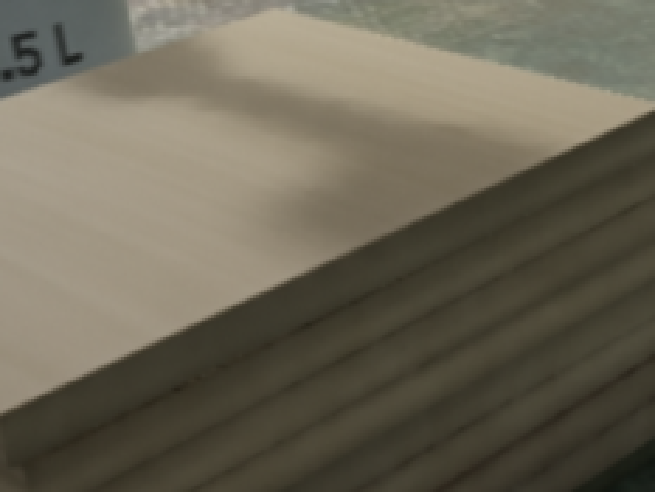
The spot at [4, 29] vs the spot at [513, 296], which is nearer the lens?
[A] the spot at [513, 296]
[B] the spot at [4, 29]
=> [A]
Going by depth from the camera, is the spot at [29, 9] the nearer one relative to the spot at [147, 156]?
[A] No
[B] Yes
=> [A]
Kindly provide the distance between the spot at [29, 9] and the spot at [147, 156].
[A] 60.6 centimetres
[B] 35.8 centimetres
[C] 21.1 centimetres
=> [B]
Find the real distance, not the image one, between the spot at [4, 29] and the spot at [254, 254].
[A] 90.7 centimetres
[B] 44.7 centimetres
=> [B]
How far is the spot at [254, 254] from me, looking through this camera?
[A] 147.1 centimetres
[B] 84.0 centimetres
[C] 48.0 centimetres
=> [C]
